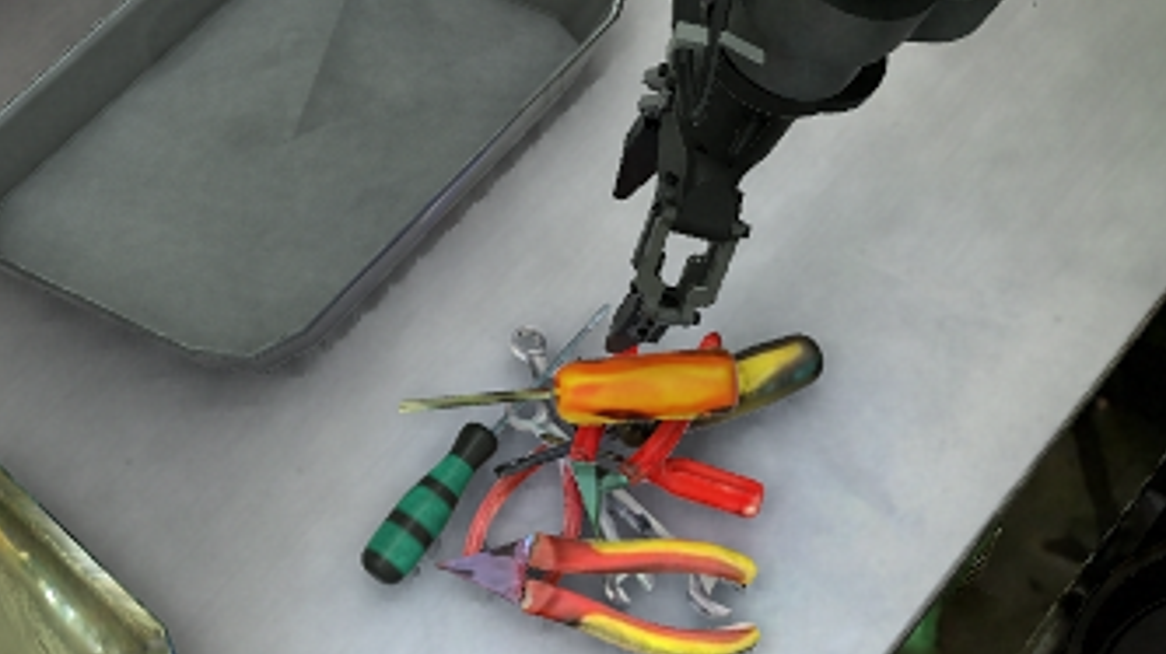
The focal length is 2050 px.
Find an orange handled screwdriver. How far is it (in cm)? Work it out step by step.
Location: (677, 375)
Endpoints: (553, 395), (738, 379)
Size in the image = √((738 - 553)² + (395 - 379)²) = 186 px
Physical size ≈ 9.1 cm
Distance = focal length × physical size / size in the image = 2050 × 9.1 / 186 = 100.3 cm
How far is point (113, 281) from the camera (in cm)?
116.1
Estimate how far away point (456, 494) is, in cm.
104.4
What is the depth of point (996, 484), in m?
1.047
